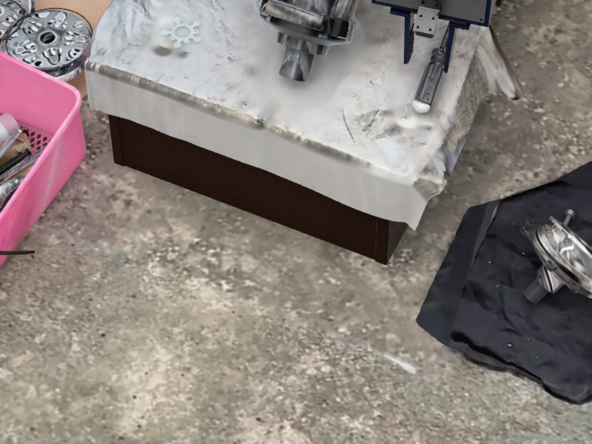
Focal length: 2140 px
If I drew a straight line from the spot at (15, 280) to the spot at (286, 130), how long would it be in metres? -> Close to 0.46 metres.
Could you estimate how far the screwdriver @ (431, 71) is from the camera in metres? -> About 2.85 metres from the camera.
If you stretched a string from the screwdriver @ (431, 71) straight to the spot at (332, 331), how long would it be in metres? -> Straight line: 0.38 metres.
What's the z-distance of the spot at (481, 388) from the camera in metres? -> Estimated at 2.87 metres.
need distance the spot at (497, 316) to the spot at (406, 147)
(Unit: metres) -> Close to 0.29 metres.
